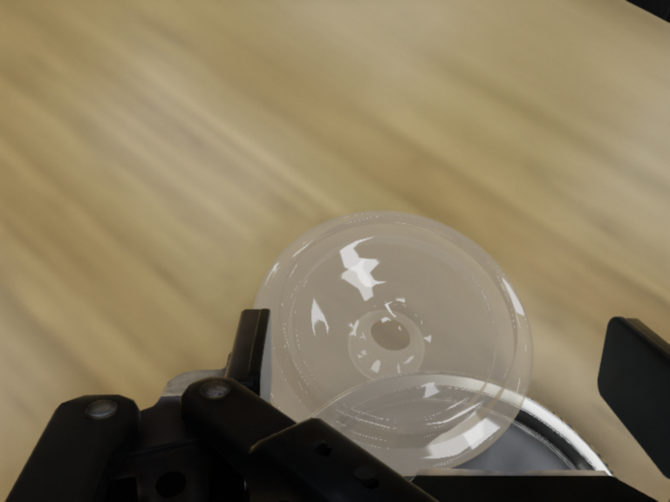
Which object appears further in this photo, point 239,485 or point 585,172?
point 585,172

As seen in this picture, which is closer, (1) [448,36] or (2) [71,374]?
(2) [71,374]

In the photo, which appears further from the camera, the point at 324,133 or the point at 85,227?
the point at 324,133

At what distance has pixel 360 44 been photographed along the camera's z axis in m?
0.281

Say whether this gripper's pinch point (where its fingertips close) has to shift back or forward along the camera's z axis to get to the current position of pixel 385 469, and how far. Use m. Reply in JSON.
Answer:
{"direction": "back", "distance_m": 0.086}

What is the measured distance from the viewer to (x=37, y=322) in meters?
0.210

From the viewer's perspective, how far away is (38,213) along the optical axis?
231 millimetres

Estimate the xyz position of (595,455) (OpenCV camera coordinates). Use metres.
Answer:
(0.080, 0.062, 0.186)

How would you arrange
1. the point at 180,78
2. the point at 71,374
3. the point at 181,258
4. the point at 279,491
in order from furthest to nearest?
the point at 180,78
the point at 181,258
the point at 71,374
the point at 279,491

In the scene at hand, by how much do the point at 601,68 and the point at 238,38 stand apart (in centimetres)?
16.7

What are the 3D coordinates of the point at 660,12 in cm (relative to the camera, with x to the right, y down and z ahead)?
(20.5, -15.0, 38.5)

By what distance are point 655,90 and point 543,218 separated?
0.093 m

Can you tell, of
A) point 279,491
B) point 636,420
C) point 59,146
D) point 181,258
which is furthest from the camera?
point 59,146

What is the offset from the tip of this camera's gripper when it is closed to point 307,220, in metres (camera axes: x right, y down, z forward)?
(-0.037, -0.033, 0.065)

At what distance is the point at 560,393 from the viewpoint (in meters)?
0.205

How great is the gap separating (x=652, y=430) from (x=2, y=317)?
20.1 centimetres

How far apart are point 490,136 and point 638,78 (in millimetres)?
81

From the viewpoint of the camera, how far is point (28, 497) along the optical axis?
8.2cm

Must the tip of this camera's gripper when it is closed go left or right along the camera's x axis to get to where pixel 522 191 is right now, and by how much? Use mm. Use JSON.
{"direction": "right", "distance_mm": 49}

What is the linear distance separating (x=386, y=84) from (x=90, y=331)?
6.27 inches

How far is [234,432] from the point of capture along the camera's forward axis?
9.7 cm

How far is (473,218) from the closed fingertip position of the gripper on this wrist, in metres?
0.081

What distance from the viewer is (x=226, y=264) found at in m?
0.224

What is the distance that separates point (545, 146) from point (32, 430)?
0.219 m

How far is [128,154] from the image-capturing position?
246mm

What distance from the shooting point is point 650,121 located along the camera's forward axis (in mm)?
265

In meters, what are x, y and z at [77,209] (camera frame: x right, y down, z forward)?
(-0.098, -0.016, 0.233)
